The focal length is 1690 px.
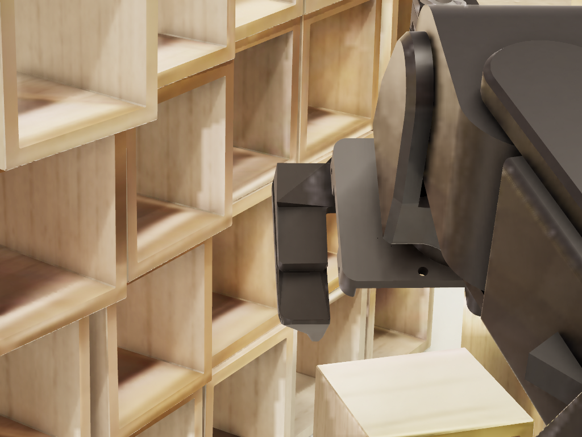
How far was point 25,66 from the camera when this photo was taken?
74.7 cm

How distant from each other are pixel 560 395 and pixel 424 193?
0.500 feet

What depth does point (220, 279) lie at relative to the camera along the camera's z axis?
953 mm

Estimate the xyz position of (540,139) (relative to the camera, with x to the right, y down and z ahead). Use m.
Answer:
(0.073, -0.023, 0.491)

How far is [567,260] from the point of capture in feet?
1.520

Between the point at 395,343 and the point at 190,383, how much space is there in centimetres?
27.5

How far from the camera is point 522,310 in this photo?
1.634ft

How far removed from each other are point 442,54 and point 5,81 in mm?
179

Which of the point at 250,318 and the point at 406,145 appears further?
the point at 250,318

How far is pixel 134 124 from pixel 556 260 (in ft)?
0.908

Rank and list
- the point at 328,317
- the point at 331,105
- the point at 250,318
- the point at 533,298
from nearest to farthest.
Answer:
the point at 533,298, the point at 328,317, the point at 250,318, the point at 331,105

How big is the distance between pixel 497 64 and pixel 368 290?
19.85 inches

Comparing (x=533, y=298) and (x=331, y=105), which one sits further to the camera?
(x=331, y=105)

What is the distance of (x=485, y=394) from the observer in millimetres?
866

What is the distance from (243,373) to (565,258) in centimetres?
51.7

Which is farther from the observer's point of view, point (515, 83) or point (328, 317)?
point (328, 317)

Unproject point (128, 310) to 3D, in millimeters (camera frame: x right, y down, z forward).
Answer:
(-84, 48, 877)

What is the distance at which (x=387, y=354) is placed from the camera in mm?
1085

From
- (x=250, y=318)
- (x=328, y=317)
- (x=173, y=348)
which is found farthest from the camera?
(x=250, y=318)

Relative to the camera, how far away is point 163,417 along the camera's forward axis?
848 millimetres

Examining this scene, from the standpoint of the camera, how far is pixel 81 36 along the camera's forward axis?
0.719 meters

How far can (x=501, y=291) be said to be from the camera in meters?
0.512

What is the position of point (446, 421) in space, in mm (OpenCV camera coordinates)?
(77, 101, 837)
